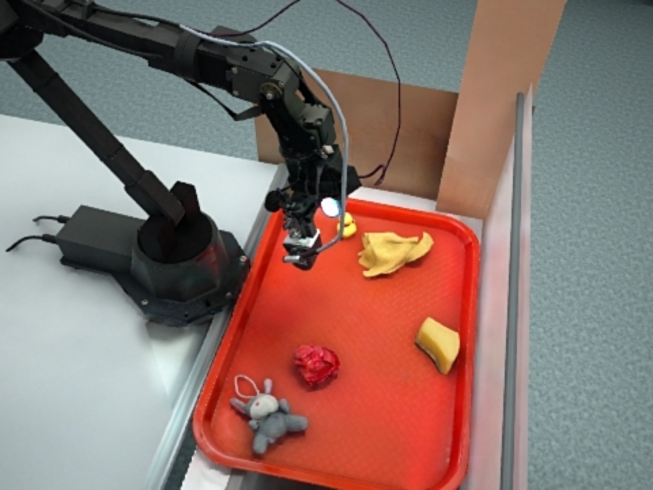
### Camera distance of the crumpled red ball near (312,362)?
671 mm

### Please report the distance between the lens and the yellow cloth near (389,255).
782 mm

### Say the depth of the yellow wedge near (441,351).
694 mm

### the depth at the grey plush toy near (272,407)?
632 mm

